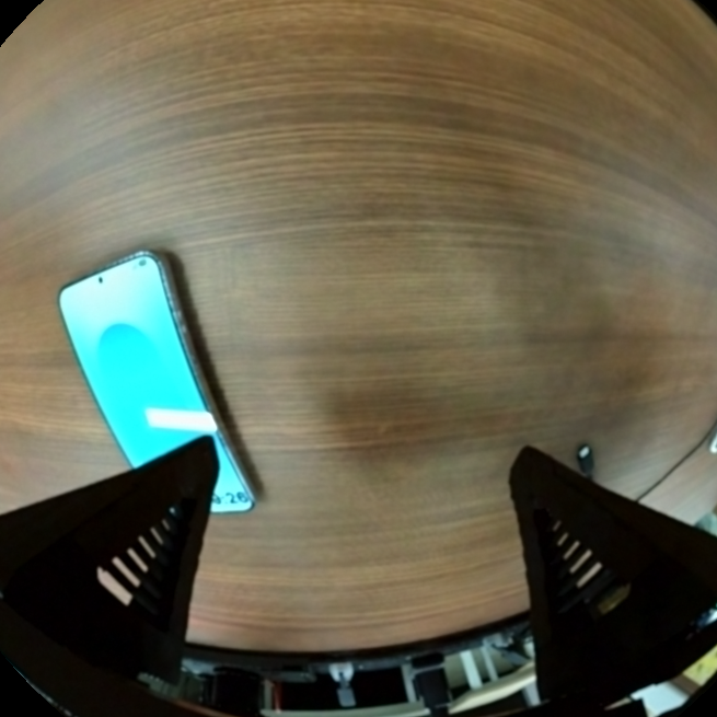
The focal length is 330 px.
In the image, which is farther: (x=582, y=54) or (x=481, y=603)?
(x=481, y=603)

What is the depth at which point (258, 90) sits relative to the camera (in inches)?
3.91

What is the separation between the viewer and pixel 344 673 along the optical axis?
27.4cm

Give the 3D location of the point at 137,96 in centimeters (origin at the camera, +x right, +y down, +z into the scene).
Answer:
(-10.1, -11.5, 9.0)

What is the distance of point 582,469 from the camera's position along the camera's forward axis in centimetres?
19.8

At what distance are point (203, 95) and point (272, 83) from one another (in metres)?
0.030

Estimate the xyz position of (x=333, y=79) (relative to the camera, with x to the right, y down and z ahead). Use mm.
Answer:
(-12, -114, 101)

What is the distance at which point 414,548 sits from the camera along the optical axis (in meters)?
0.214

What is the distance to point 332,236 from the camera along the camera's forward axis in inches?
5.03

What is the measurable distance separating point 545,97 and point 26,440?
0.387 meters

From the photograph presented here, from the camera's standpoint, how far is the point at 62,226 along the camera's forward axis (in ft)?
0.352

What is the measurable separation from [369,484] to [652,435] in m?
0.262

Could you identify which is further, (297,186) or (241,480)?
(241,480)

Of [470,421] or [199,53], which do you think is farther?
[470,421]

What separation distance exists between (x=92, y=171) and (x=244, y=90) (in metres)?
0.081

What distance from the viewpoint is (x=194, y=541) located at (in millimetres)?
77

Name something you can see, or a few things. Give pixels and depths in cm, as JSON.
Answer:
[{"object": "phone", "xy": [127, 368], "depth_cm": 13.0}]

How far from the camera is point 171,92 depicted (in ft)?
0.305
